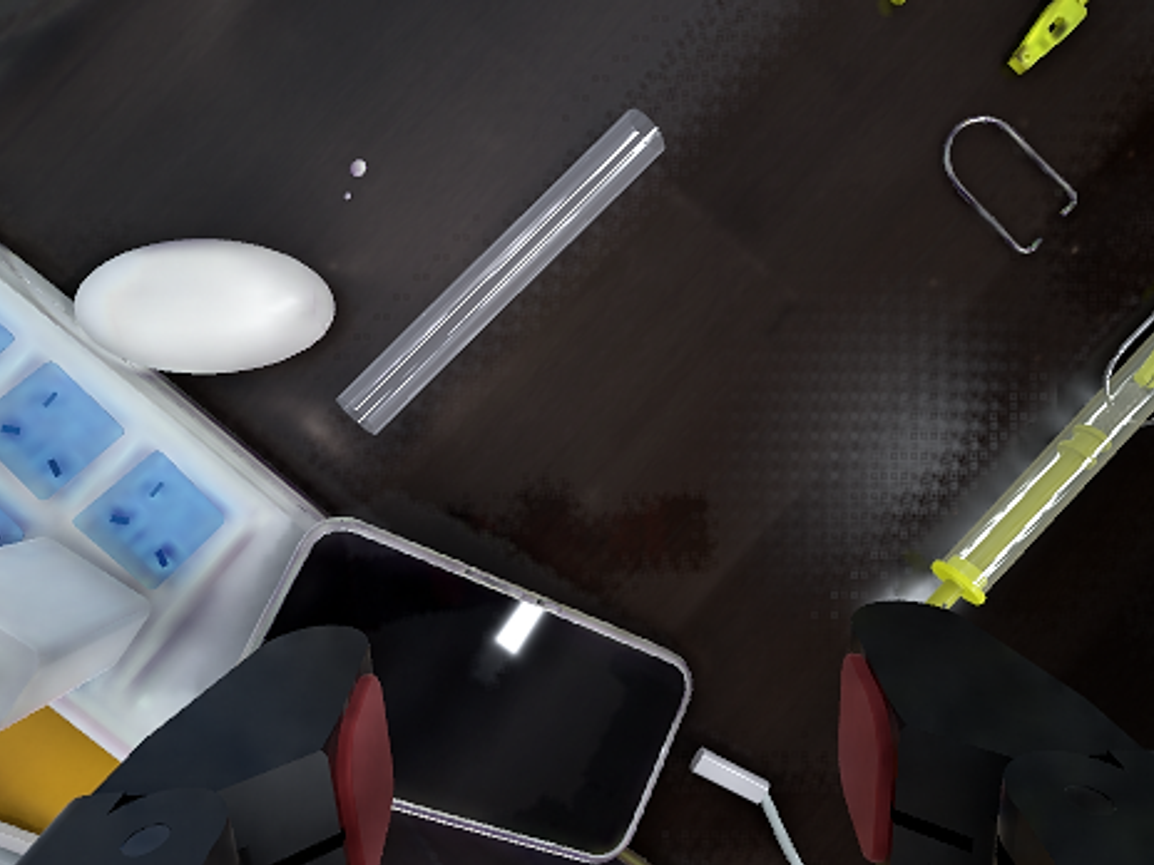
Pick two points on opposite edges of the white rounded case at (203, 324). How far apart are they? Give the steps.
Physical span ≈ 4.3 cm
Edge pixels: (203, 238), (203, 372)
Span in the image = 372 − 238 = 134 px
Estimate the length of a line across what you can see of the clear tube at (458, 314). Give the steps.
Physical span ≈ 14.7 cm
Edge pixels: (353, 419), (653, 122)
Span in the image = √((653 − 353)² + (419 − 122)²) = 422 px
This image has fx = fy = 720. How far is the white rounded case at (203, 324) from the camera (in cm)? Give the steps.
Depth = focal length × physical span / span in the image = 720 × 4.3 / 134 = 23.1 cm
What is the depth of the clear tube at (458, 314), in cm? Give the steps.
Depth = focal length × physical span / span in the image = 720 × 14.7 / 422 = 25.1 cm
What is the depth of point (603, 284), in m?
0.271
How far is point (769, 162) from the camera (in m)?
0.274
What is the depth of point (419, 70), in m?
0.263
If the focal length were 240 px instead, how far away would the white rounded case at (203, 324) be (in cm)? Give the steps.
Depth = focal length × physical span / span in the image = 240 × 4.3 / 134 = 7.7 cm
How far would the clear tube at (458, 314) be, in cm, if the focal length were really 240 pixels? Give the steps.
Depth = focal length × physical span / span in the image = 240 × 14.7 / 422 = 8.4 cm
